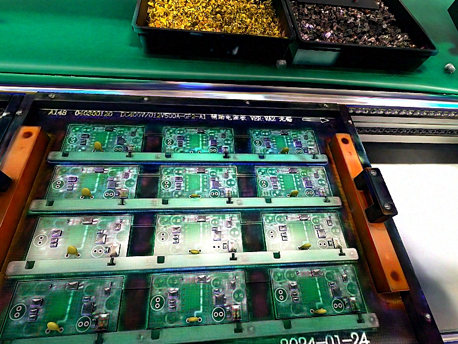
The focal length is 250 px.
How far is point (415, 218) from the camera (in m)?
0.344
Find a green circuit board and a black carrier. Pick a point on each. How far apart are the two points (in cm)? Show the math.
Green circuit board: pixel (223, 286), depth ≈ 17.8 cm
Black carrier: pixel (22, 151), depth ≈ 19.8 cm
Gap in the image plane ≈ 18.6 cm
Depth gap = 19.8 − 17.8 = 2.0 cm
Straight-line distance = √(gap in the image plane² + depth gap²) = √(18.6² + 2.0²) = 18.7 cm
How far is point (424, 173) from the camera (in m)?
0.387
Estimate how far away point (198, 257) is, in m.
0.183
